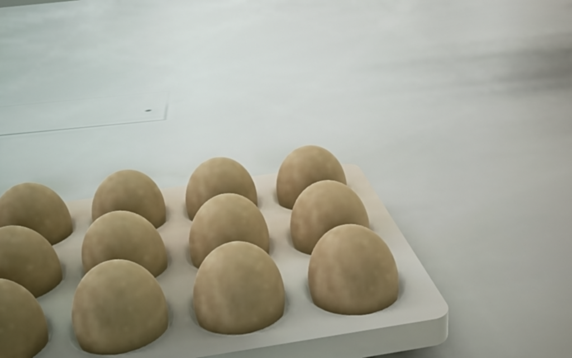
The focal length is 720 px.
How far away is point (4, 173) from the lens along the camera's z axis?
0.562 m

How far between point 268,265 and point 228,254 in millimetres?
18

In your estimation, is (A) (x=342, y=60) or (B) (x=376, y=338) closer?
(B) (x=376, y=338)

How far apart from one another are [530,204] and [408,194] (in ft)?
0.250

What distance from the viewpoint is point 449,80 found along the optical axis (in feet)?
2.251

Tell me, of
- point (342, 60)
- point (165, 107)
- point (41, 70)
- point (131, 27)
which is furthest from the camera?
point (131, 27)

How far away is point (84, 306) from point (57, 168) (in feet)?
0.933

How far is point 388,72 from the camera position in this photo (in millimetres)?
725

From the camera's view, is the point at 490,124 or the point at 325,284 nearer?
the point at 325,284

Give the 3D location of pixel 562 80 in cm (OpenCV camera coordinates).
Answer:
(25.4, -9.1, 66.3)

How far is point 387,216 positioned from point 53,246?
18.2 centimetres

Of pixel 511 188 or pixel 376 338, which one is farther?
pixel 511 188

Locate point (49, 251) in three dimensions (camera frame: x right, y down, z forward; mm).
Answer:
(-116, 36, 356)

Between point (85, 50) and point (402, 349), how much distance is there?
708mm

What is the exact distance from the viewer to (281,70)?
29.87 inches

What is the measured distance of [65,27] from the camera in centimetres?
104.0

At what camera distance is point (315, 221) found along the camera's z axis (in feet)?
1.177

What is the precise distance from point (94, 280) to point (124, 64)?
22.10 inches

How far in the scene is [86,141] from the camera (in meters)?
0.612

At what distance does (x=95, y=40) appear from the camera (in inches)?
37.37

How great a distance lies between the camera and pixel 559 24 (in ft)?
2.767

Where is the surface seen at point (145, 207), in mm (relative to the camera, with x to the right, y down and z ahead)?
(-77, 15, 395)

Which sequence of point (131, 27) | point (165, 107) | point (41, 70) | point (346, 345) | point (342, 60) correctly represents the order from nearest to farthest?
point (346, 345)
point (165, 107)
point (342, 60)
point (41, 70)
point (131, 27)
